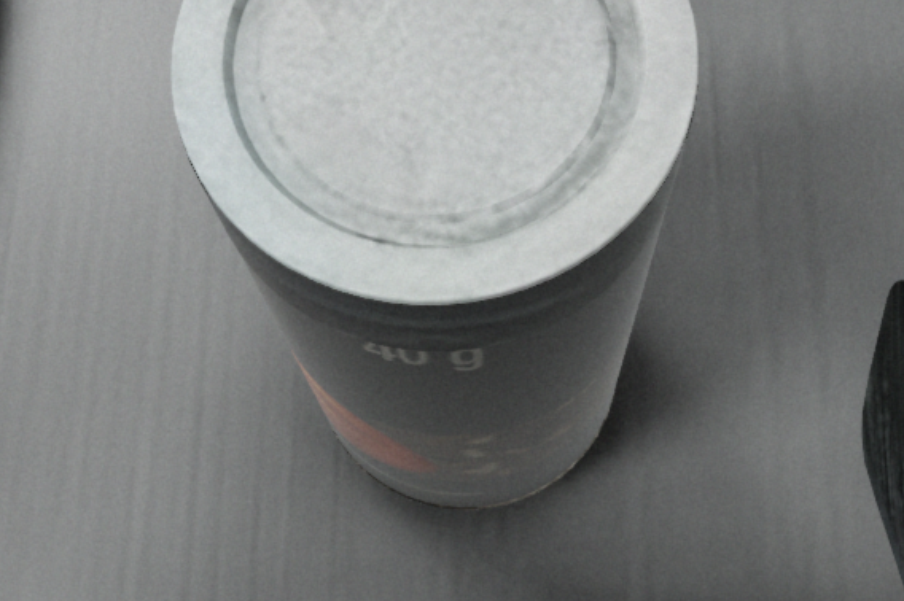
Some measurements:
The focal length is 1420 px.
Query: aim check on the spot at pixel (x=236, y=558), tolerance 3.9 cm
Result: No.
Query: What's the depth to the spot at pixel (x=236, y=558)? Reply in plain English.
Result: That's 18 cm.
